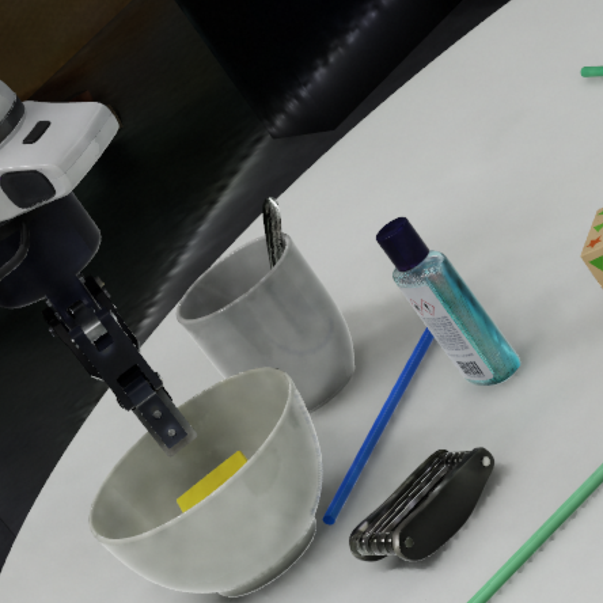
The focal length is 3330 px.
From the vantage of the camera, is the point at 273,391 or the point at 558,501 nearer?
the point at 558,501

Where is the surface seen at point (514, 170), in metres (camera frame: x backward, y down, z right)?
(-2.292, -0.090, 0.146)

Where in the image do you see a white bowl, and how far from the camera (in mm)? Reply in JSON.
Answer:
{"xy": [254, 553], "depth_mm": 1944}

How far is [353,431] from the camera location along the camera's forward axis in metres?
2.091

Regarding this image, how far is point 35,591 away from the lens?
2194 millimetres

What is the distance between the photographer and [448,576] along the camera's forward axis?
1.844 metres

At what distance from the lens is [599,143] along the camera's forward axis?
2237mm

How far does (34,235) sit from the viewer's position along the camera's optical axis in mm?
1882

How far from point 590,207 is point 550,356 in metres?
0.184

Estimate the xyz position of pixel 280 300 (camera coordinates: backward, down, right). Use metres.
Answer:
(-2.116, 0.000, -0.013)

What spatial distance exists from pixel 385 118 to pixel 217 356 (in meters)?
0.461

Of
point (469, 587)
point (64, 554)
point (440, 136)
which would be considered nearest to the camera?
point (469, 587)

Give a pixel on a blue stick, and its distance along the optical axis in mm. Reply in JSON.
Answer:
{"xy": [393, 404], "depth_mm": 2075}

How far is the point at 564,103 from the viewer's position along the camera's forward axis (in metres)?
2.339

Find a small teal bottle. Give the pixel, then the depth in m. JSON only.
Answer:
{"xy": [473, 356], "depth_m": 2.007}

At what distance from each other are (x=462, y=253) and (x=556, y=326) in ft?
0.666

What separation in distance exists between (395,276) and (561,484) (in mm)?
214

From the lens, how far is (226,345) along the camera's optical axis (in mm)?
2125

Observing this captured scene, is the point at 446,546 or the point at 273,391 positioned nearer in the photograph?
the point at 446,546

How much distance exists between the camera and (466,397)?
202.9cm
